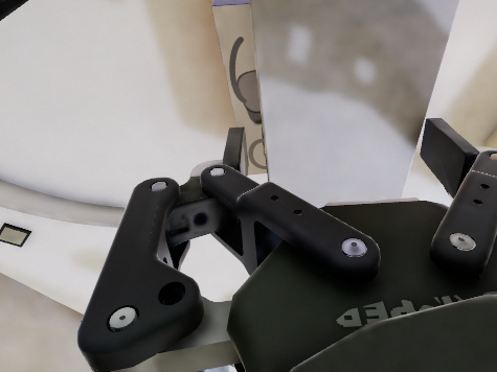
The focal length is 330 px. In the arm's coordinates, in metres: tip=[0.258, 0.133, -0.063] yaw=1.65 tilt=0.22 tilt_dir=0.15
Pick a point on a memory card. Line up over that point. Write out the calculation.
Memory card: at (19, 237)
Spot straight below the gripper: (321, 93)
Gap right in the picture ≈ -0.289 m
Gap up in the picture ≈ -0.177 m
Picture right, in the arm's axes = (cos(yaw), sin(yaw)) = (cos(1.65), sin(1.65)) = (-0.079, 0.997)
Picture up, in the arm's axes = (-sin(yaw), cos(yaw)) = (-0.997, -0.079)
Move = gap right × picture right + gap up × picture up = -0.289 × (-0.079, 0.997) + (-0.177) × (-0.997, -0.079) = (0.199, -0.274) m
Goal = tip + move = (0.258, 0.133) + (0.199, -0.274) = (0.457, -0.141) m
Distance to move = √(0.199² + (-0.274)²) = 0.339 m
Lined up to begin with (within 0.02 m)? 0.339 ≥ 0.02, so no
